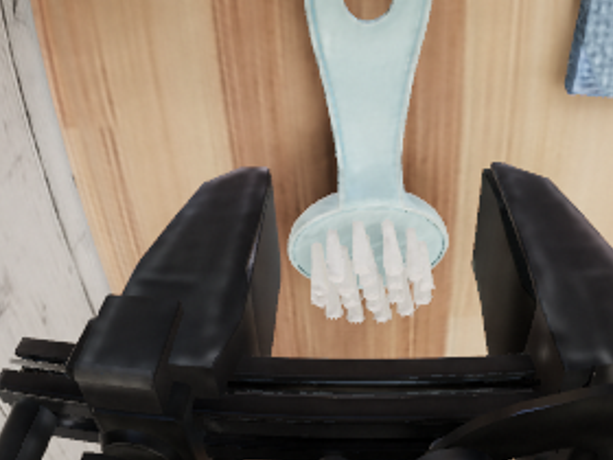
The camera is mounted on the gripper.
**Question:** depth from camera for the light blue brush at pixel (395, 226)
Measure in mm. Digits only.
**Answer:** 142

**Question:** Which is nearer to us in this shot, the spot at (235, 301) or the spot at (585, 147)?
**Answer:** spot at (235, 301)

**Question:** is the spot at (228, 364) behind the spot at (318, 16) depth-wise
**Answer:** No.

**Question:** Now determine: the spot at (565, 345) or the spot at (480, 44), which is farther from the camera?
**Answer:** spot at (480, 44)

**Question:** Say the depth of the spot at (103, 44). Measure in mm. Digits only.
**Answer:** 142

**Question:** Tell me how far it is between the spot at (103, 44) and the light blue brush at pixel (395, 226). Measure in mm. Digits only.
**Answer:** 87

